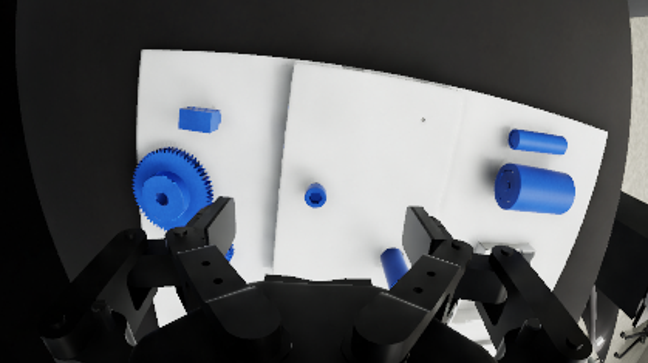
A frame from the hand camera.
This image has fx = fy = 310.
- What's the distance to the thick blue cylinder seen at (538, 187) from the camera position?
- Looks like 6.9 inches.
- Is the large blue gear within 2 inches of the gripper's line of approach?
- nope
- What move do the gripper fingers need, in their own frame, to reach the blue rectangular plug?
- The fingertips need to go 2.7 inches left, 1.7 inches up and 1.2 inches forward.
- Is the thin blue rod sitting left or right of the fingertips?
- Looks like right.
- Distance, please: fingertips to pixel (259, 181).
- Roughly 2.7 inches.
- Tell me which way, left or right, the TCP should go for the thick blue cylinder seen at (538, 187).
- From what I can see, right.
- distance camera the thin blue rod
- Maybe 7.3 inches.
